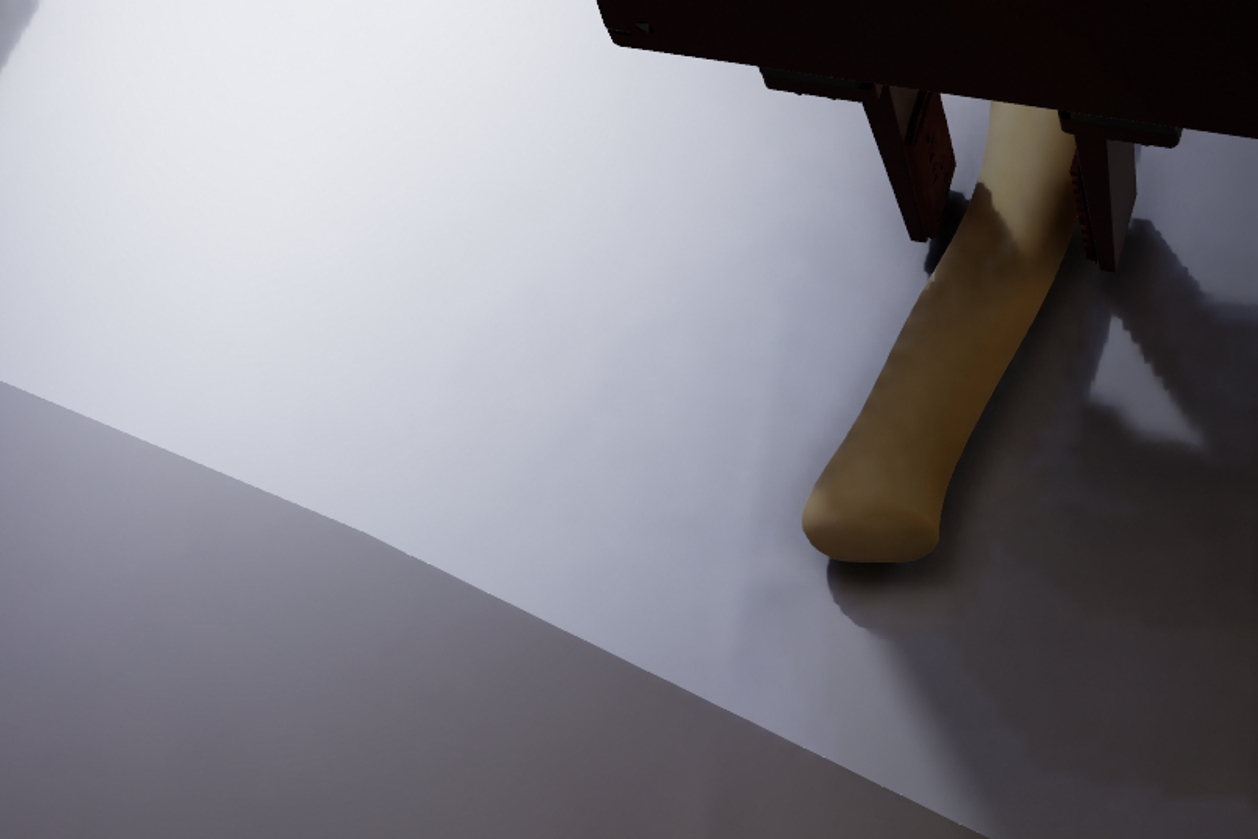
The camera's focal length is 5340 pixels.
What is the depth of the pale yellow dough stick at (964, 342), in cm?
126.2
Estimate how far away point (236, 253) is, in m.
1.305
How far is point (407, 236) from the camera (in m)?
1.298
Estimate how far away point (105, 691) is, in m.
1.257
